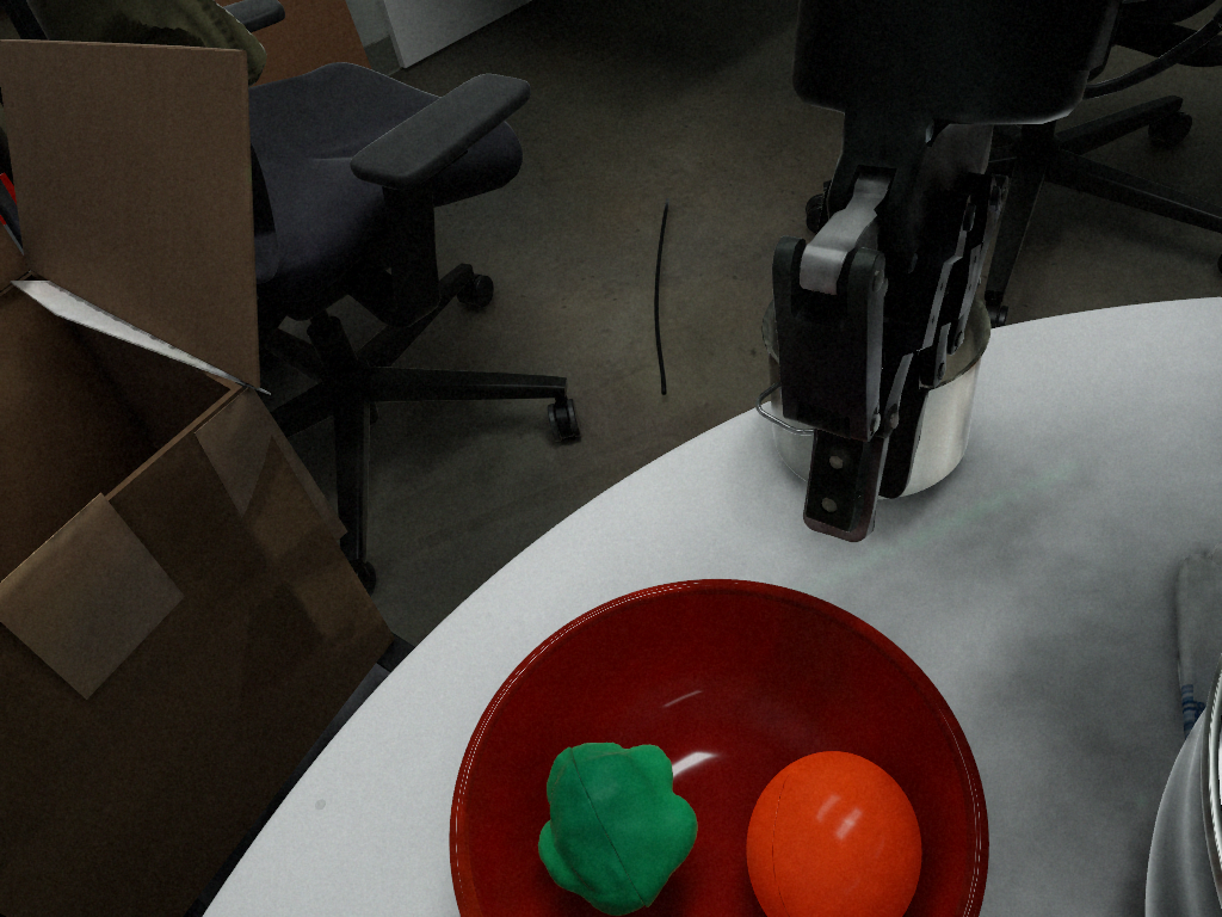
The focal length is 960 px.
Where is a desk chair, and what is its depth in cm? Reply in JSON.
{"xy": [1036, 159], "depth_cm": 159.0}
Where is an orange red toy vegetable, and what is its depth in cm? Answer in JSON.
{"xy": [814, 848], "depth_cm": 27.4}
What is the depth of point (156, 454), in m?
0.46
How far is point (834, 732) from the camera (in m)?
0.34
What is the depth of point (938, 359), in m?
0.30
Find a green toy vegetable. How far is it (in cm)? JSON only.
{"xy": [621, 837], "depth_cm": 28.2}
